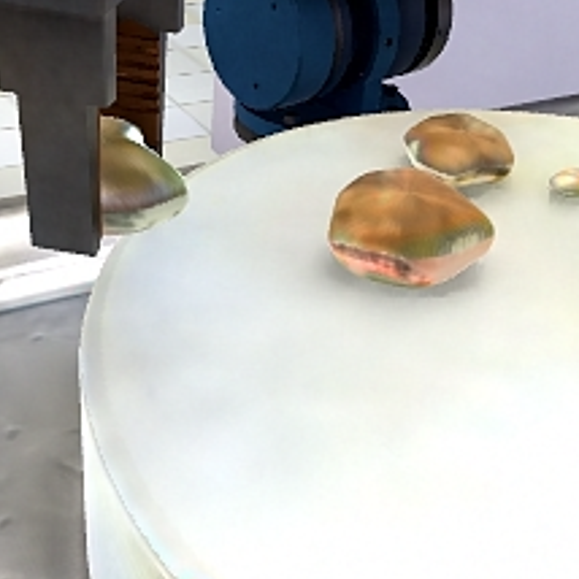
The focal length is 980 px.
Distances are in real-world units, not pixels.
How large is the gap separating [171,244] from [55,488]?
0.097 meters

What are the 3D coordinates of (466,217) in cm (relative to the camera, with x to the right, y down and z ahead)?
(6.0, -2.4, 32.7)

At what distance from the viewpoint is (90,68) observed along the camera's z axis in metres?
0.201

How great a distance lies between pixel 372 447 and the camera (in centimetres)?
26.5

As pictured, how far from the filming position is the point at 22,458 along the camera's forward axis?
366 mm

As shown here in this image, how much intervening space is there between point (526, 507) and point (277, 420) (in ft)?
0.230

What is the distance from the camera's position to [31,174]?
8.62 inches

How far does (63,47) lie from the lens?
199 mm

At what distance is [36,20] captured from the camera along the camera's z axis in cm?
19.7

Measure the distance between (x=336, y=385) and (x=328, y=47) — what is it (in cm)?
35.6

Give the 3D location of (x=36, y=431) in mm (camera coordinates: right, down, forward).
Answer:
(-96, 54, 378)

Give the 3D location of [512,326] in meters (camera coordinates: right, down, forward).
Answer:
(0.074, 0.012, 0.320)

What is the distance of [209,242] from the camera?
349 mm

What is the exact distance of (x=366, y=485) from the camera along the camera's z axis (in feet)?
0.829

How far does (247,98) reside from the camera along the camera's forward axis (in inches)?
24.94
